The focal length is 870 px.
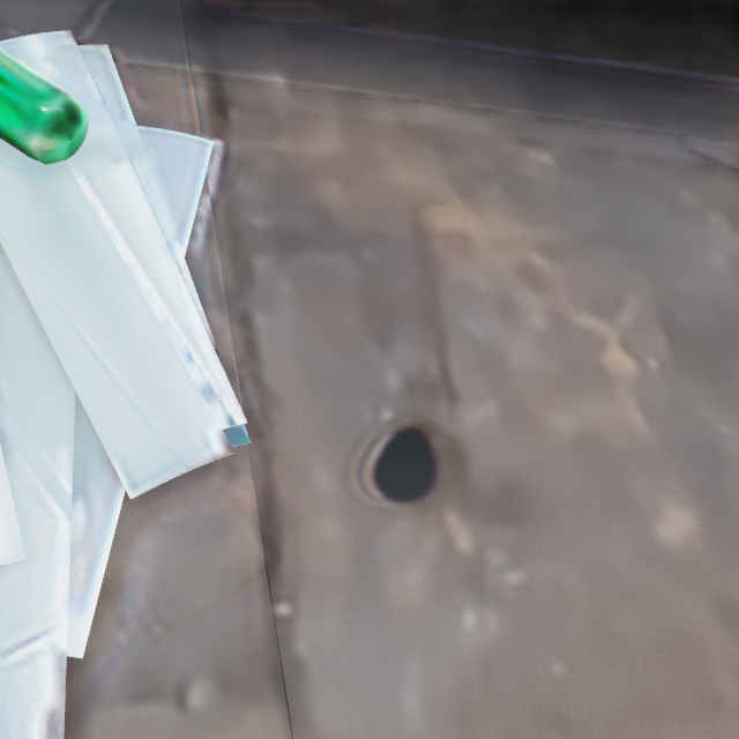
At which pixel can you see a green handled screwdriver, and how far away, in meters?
(47, 113), 0.216 meters

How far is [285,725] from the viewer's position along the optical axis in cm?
17.0

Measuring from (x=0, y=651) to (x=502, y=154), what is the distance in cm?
19.5

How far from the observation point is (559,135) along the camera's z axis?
28.0 cm

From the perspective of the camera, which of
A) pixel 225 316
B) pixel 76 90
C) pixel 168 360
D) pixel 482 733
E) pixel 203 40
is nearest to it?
pixel 482 733

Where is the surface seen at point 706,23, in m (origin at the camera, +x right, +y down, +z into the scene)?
(0.127, -0.131, 0.330)

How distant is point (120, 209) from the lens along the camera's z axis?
222 mm

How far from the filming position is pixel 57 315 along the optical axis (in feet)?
0.66

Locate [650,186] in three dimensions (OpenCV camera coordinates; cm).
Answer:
(8.9, -5.8, 27.5)

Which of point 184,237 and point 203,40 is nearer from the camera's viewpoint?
point 184,237

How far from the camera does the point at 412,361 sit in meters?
0.22

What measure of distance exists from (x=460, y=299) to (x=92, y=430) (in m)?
0.10

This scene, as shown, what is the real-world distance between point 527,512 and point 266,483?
2.42 inches

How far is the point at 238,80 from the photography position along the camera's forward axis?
265 mm

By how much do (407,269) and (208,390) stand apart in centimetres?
7.0

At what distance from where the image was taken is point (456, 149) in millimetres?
267

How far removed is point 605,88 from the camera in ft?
0.98

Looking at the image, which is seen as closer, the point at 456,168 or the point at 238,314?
the point at 238,314
